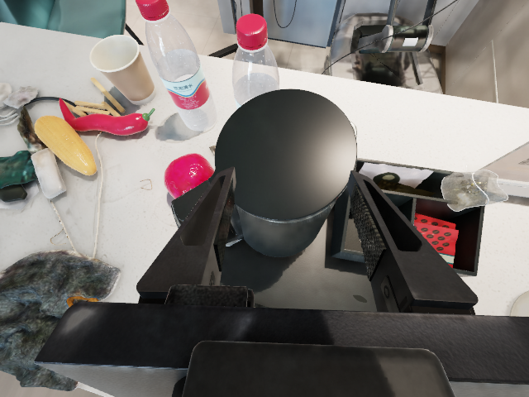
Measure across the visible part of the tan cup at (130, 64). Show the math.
Physical size ≈ 7.1 cm
Edges: (112, 84), (141, 54)
Size in the image = √((141 − 112)² + (84 − 54)²) = 42 px
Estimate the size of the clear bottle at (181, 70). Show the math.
Physical size ≈ 17.2 cm
Edges: (156, 20), (210, 127)
Size in the image = √((210 − 156)² + (127 − 20)²) = 120 px
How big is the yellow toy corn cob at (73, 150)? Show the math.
Physical size ≈ 13.0 cm
Edges: (40, 117), (95, 172)
Size in the image = √((95 − 40)² + (172 − 117)²) = 78 px
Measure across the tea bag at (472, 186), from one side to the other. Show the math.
Physical size ≈ 4.3 cm
Edges: (469, 171), (477, 206)
Size in the image = √((477 − 469)² + (206 − 171)²) = 36 px
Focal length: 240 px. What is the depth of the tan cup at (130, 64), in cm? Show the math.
Distance from the camera = focal length × physical size / size in the image = 240 × 7.1 / 42 = 40.6 cm
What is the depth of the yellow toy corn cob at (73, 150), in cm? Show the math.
Distance from the camera = focal length × physical size / size in the image = 240 × 13.0 / 78 = 40.0 cm
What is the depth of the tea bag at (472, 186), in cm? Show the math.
Distance from the camera = focal length × physical size / size in the image = 240 × 4.3 / 36 = 28.7 cm
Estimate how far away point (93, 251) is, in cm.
36.7
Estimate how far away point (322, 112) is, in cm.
19.5
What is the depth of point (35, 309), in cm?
32.1
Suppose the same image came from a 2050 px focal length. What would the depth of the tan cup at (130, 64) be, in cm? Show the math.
Distance from the camera = focal length × physical size / size in the image = 2050 × 7.1 / 42 = 346.5 cm
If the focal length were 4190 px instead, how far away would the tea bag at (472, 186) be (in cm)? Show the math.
Distance from the camera = focal length × physical size / size in the image = 4190 × 4.3 / 36 = 500.5 cm
